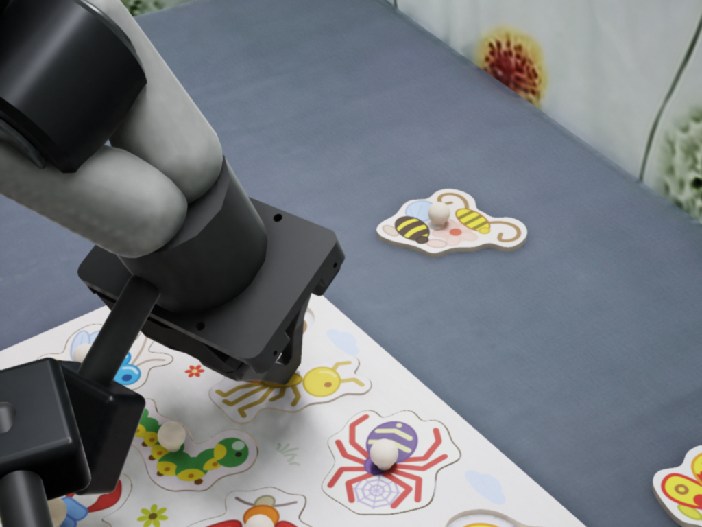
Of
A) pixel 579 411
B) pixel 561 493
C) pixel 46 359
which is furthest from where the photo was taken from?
pixel 579 411

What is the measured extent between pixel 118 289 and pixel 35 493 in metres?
0.168

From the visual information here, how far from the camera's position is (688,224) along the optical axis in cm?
69.2

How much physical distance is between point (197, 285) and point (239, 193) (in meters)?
0.040

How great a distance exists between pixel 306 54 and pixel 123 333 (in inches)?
17.10

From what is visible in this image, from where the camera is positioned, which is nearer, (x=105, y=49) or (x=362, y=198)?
(x=105, y=49)

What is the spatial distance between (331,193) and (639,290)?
193 millimetres

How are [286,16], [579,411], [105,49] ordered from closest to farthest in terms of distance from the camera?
[105,49] → [579,411] → [286,16]

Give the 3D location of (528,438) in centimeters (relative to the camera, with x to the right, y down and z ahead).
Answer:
(8.2, 8.1, 56.5)

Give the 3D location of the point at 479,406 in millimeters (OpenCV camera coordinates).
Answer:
(61, 68, 583)

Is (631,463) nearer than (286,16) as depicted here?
Yes

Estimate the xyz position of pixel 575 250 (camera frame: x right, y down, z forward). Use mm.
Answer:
(124, -7, 677)

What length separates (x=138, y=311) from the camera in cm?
48.0

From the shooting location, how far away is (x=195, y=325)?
0.494m

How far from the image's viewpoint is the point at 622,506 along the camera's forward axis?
1.742 ft

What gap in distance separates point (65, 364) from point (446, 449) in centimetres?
17.6

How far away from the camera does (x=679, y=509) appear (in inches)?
20.62

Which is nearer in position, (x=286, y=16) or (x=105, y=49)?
(x=105, y=49)

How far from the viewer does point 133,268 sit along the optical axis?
0.478 m

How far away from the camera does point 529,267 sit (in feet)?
2.185

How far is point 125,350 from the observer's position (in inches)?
18.88

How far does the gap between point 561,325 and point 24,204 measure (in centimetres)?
29.8

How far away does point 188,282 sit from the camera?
1.567 ft
